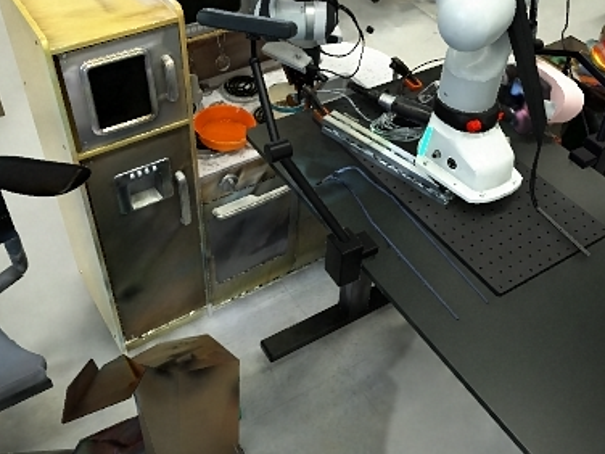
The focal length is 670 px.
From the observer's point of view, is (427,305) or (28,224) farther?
(28,224)

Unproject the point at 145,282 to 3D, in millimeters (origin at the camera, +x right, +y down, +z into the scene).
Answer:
(-421, 148, 1819)

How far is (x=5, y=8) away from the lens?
146.2cm

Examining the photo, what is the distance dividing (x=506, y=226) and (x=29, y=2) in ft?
3.489

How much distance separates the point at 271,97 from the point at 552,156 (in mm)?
772

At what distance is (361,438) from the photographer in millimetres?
1814

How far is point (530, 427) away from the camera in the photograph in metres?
1.015

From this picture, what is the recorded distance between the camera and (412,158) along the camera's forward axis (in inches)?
53.83

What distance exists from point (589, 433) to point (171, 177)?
105.8cm

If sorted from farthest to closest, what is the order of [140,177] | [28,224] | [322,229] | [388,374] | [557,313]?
[28,224] > [322,229] > [388,374] > [140,177] > [557,313]

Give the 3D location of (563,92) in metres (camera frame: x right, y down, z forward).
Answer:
(0.549, -0.282, 1.392)

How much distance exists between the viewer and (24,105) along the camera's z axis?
2.801 m

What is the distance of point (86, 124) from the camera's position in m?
1.401

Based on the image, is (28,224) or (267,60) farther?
(28,224)

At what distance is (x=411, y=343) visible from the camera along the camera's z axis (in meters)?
2.031

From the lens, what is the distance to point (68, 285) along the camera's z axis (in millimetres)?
2143

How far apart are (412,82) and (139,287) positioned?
0.894m

